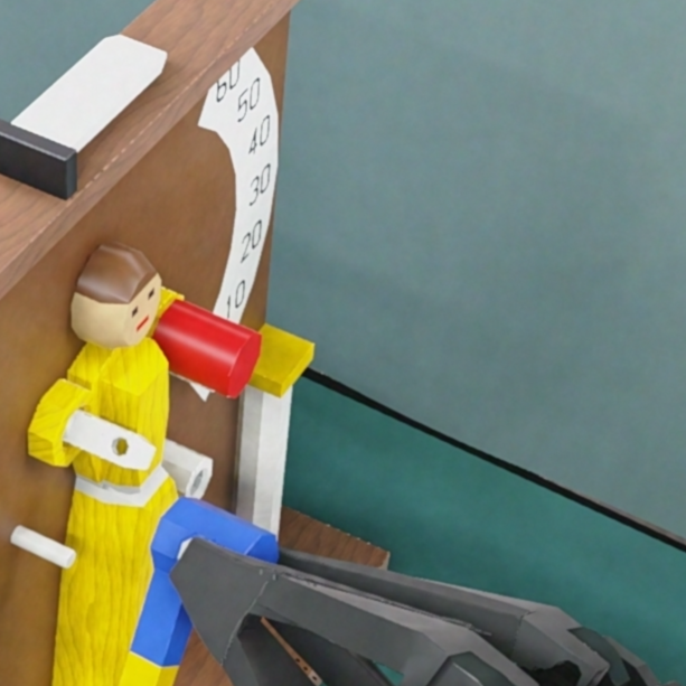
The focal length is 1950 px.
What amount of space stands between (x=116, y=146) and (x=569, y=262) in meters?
0.28

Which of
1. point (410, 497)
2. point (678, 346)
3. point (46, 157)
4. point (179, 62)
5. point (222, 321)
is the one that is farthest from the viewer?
point (410, 497)

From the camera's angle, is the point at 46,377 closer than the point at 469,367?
Yes

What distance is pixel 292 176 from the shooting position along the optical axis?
2.462ft

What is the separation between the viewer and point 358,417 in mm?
776

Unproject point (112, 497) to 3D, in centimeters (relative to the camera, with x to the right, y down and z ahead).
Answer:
(-6.3, 4.2, 53.5)

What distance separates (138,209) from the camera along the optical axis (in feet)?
1.67

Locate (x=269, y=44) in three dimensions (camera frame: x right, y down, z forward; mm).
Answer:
(-21, -84, 547)

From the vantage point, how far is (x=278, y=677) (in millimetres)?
437

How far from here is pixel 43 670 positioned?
1.874 feet

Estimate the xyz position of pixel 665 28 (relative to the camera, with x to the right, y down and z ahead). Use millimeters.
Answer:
(104, -101, 628)

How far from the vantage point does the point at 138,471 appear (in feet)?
1.73

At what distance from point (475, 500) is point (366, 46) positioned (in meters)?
0.18

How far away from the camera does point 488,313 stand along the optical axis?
2.407ft

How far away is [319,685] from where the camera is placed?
2.229 feet

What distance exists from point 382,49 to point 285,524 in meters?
0.17

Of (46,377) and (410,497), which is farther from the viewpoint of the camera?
(410,497)

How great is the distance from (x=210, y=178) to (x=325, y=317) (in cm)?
23.8

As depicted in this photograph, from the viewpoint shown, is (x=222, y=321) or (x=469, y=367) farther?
(x=469, y=367)

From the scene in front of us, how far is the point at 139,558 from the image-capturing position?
545 mm

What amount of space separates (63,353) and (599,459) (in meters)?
0.30

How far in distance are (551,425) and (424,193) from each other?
10.4cm

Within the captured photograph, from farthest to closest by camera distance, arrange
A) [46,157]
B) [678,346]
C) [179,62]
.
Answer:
[678,346], [179,62], [46,157]
